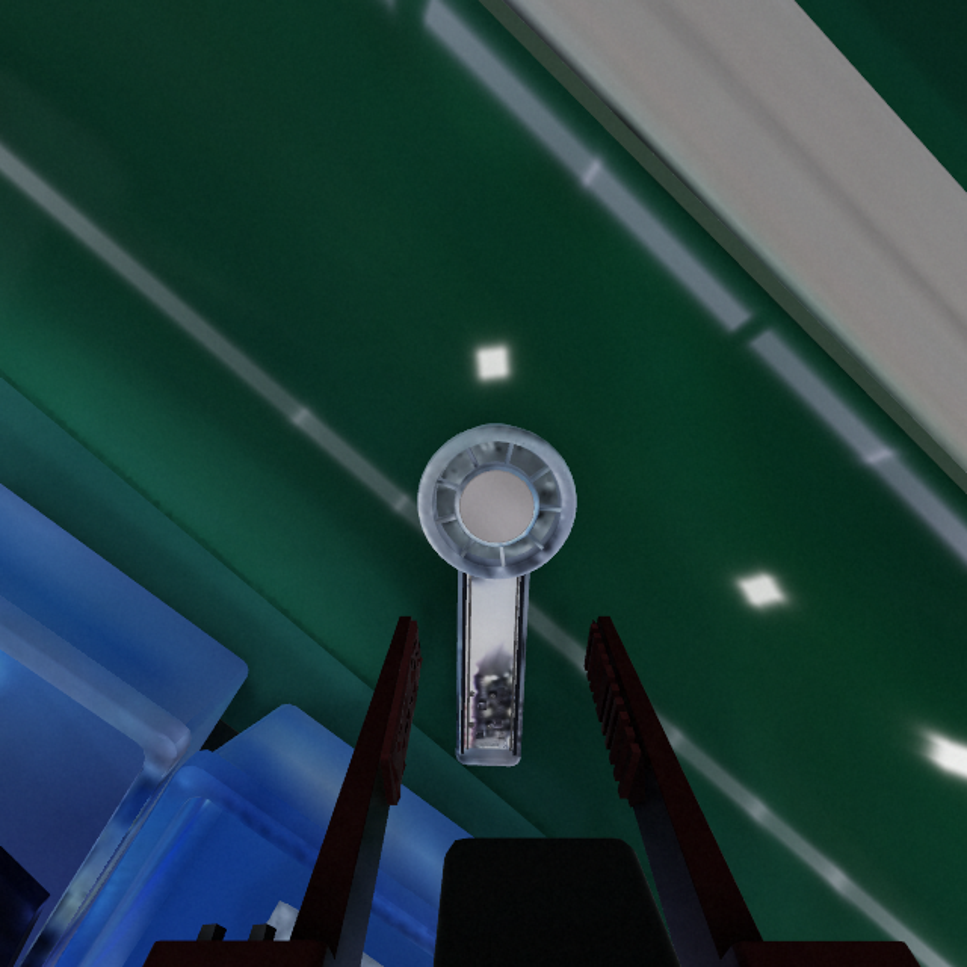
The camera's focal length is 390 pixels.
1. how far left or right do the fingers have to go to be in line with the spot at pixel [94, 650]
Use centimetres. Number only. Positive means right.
-15.4
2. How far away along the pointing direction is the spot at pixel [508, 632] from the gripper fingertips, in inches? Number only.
1.0
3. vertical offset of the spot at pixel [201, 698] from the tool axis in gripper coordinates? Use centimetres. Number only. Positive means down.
4.3
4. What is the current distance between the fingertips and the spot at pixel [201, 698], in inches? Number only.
5.2
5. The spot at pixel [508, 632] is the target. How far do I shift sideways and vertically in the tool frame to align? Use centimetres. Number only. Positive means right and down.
0.4, 2.2
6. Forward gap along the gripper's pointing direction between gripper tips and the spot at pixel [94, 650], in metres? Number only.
0.008
